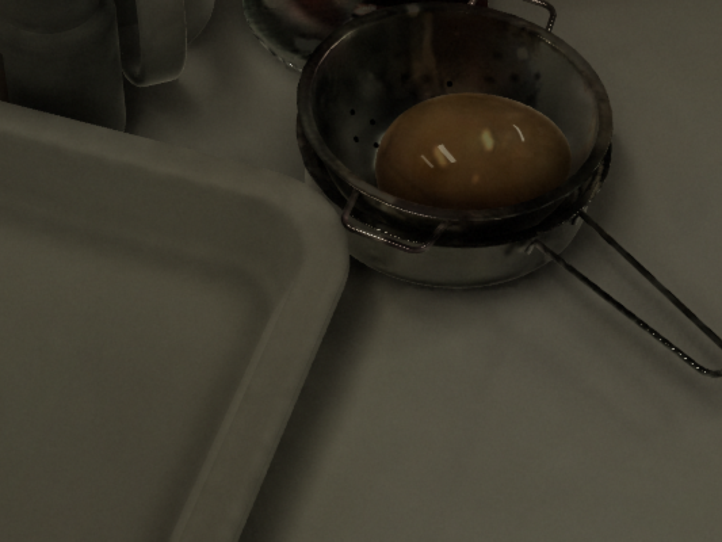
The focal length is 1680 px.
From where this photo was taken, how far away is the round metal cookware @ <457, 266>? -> 0.52 meters
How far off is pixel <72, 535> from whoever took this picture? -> 0.46 meters
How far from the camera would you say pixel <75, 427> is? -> 0.48 meters
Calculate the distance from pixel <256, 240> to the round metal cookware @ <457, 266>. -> 0.06 meters
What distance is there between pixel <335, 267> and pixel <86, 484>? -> 0.09 meters
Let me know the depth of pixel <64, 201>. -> 0.52 meters
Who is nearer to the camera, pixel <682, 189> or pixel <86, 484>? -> pixel <86, 484>
